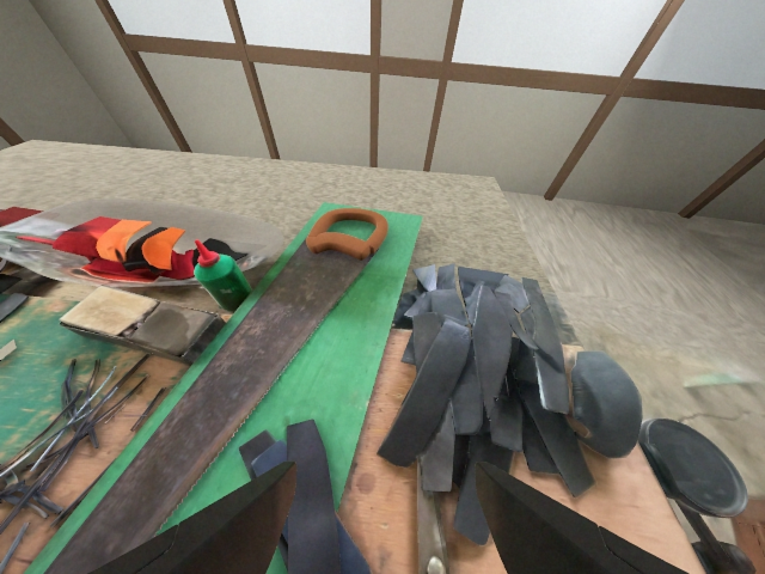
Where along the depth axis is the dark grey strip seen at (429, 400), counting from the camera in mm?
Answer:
237 mm
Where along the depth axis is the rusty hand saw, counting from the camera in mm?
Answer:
198 mm
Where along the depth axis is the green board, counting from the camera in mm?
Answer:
291 mm
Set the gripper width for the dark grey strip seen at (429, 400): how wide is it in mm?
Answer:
39 mm
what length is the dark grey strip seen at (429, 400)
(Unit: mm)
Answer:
167 mm
